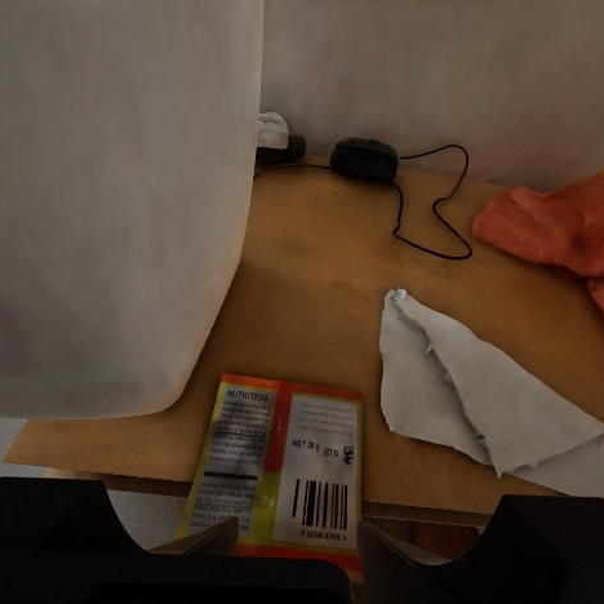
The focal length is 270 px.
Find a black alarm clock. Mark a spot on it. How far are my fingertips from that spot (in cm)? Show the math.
Where the fingertips would meet: pixel (298, 526), depth ≈ 13.1 cm
Black alarm clock: pixel (350, 155), depth ≈ 40.2 cm
Forward = object depth - fingertip depth = 40.2 - 13.1 = 27.1 cm
Right of the fingertips ≈ 6.9 cm
Down from the fingertips ≈ -33.6 cm
Distance = √(forward² + right² + down²) = √(27.1² + 6.9² + (-33.6)²) = 43.7 cm
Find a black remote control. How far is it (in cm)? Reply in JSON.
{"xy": [300, 146], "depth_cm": 41.7}
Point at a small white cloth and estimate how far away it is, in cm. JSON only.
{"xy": [445, 394], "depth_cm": 24.9}
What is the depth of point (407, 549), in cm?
8.7
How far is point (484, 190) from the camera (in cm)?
45.5
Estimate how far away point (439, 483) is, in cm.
21.0
